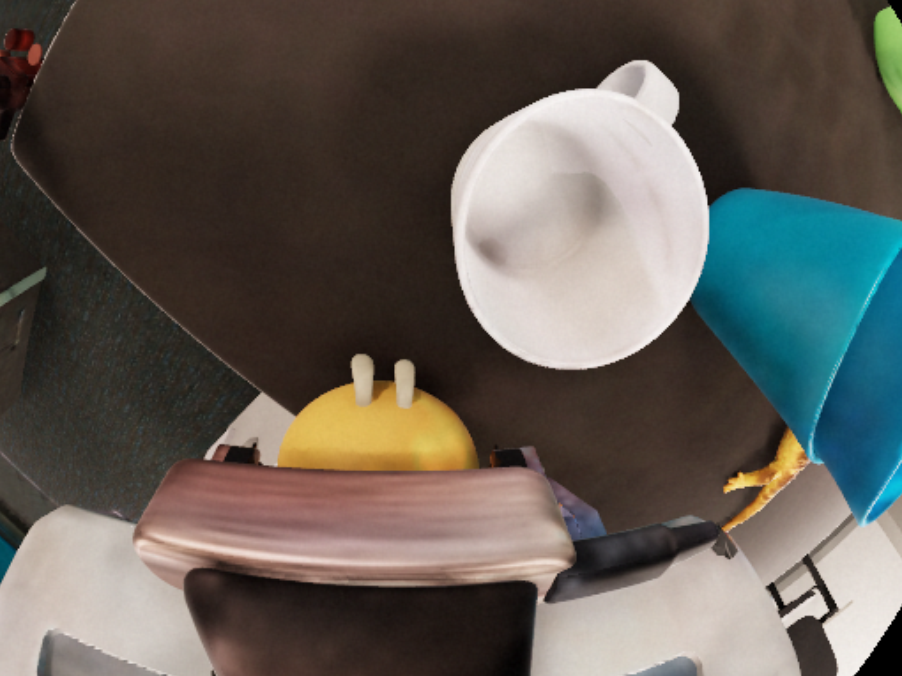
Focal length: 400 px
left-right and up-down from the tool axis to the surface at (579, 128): Right: 60 millimeters; up: 109 millimeters
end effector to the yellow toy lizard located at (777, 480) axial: 9 millimeters
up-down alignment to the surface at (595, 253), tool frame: Up: 70 millimeters
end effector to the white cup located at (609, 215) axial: 20 millimeters
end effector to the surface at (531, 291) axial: 13 millimeters
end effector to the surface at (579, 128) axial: 13 millimeters
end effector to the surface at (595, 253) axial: 18 millimeters
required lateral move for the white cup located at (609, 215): Right
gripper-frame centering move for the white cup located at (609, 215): Right: 77 millimeters; up: 83 millimeters
